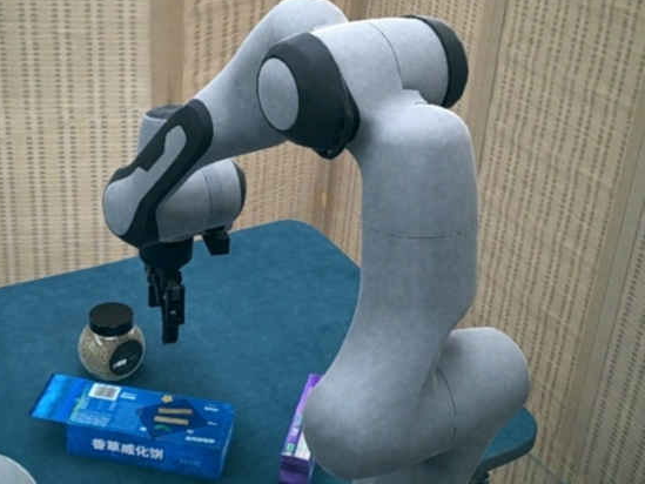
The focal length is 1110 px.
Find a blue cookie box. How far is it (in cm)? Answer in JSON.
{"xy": [179, 449], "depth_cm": 148.0}
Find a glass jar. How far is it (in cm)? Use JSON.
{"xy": [109, 353], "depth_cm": 162.8}
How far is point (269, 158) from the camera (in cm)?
256.3
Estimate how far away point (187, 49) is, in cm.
225.2
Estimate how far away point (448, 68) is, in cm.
107.2
